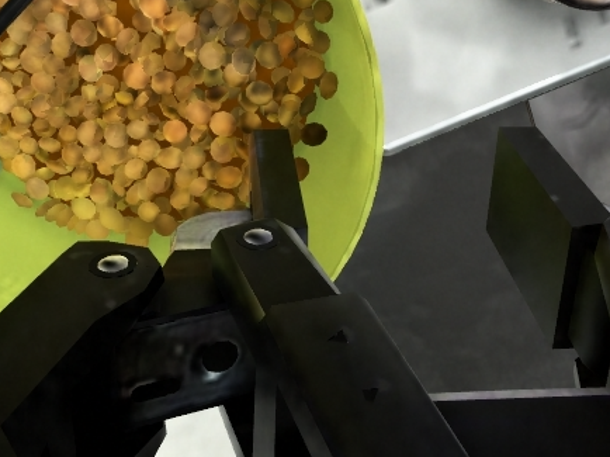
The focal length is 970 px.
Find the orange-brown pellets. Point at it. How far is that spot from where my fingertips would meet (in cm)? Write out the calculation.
Where the fingertips would meet: at (388, 176), depth ≈ 17.3 cm
Orange-brown pellets: at (284, 63), depth ≈ 21.5 cm
Ahead = object depth - fingertip depth = 21.5 - 17.3 = 4.2 cm
Right of the fingertips ≈ -1.8 cm
Down from the fingertips ≈ -2.6 cm
Straight-line distance = sqrt(ahead^2 + right^2 + down^2) = sqrt(4.2^2 + (-1.8)^2 + (-2.6)^2) = 5.3 cm
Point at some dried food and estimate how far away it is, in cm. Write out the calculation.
Position in the image: (113, 48)
Edges: (45, 19), (175, 100)
Apparent size = sqrt((175 - 45)^2 + (100 - 19)^2) = 153 px
True size ≈ 3.3 cm
Depth = focal length * true size / apparent size = 970 * 3.3 / 153 = 20.9 cm
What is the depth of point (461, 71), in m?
0.245
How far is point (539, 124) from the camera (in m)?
1.212
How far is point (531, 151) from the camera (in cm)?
15.8
